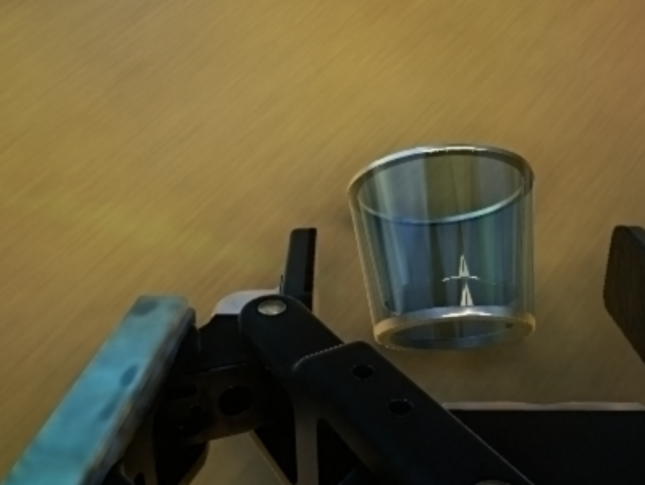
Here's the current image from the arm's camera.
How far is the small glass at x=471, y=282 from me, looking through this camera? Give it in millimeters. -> 152 mm
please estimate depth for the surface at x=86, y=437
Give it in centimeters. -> 8.5 cm
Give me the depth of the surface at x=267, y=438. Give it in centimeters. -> 12.3 cm
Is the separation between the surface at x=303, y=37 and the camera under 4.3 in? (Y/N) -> N
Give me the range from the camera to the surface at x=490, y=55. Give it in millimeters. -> 236 mm
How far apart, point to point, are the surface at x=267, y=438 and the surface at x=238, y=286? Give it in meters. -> 0.079 m
